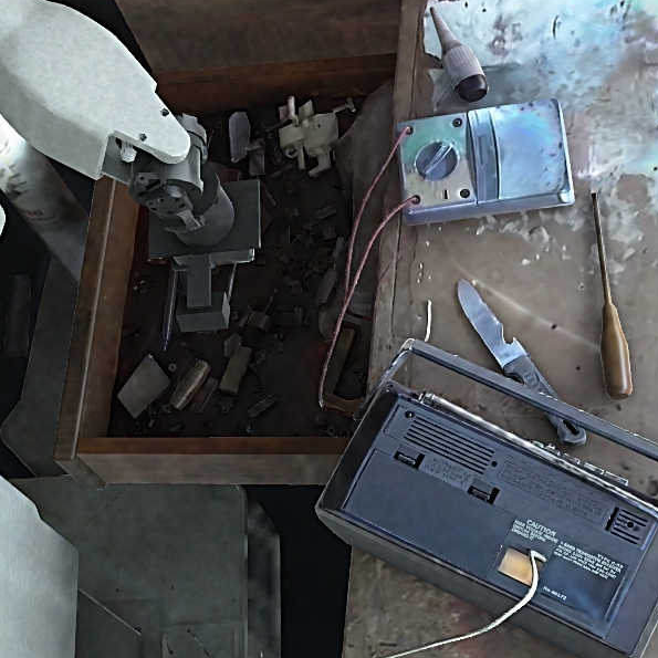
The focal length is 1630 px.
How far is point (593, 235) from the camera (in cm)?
140.1
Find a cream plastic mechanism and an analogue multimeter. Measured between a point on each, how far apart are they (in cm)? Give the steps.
Cream plastic mechanism: at (314, 131), depth: about 160.9 cm
Analogue multimeter: at (460, 146), depth: about 141.9 cm
Gap across the image: about 12.2 cm
Depth gap = 160.9 - 141.9 = 19.0 cm
Distance = sqrt(gap across the image^2 + depth gap^2) = sqrt(12.2^2 + 19.0^2) = 22.6 cm
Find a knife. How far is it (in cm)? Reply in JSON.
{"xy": [524, 372], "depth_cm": 135.3}
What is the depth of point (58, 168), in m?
2.444
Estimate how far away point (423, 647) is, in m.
1.217
